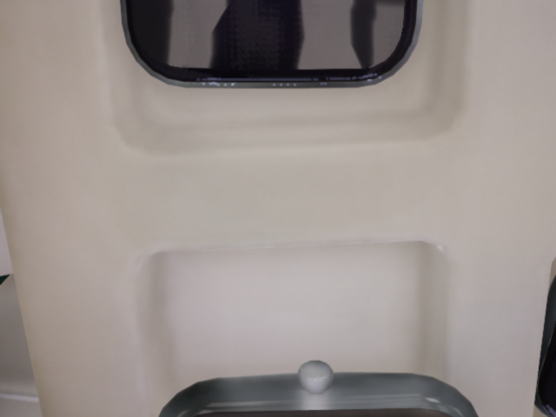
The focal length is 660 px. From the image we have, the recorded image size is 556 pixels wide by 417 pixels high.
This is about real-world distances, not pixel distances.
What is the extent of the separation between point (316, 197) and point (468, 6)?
0.039 metres

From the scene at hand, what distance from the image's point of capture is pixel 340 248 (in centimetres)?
13.1

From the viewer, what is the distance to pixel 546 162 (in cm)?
11.1

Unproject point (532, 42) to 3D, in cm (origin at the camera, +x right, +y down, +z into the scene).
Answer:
(4.0, -2.6, 10.4)

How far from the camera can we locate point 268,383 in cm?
9.7

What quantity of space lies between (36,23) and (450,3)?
6.8 centimetres

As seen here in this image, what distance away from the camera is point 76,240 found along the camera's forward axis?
118 millimetres

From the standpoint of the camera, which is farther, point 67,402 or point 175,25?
point 67,402

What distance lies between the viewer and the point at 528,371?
12.6cm

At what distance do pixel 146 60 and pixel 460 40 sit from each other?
52 millimetres

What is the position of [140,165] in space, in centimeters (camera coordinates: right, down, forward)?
(-2.4, -0.7, 11.2)

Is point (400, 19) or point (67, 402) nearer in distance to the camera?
point (400, 19)

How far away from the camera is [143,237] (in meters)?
0.117

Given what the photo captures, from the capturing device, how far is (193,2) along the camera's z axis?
4.12 inches

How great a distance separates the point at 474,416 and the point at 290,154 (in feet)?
0.164

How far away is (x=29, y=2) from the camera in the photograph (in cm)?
10.3

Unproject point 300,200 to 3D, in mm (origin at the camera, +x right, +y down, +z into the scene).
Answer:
(4, -1, 114)

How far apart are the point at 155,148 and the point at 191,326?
0.043 m

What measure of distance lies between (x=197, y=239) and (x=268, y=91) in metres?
0.030

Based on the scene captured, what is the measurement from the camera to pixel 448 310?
0.401 feet
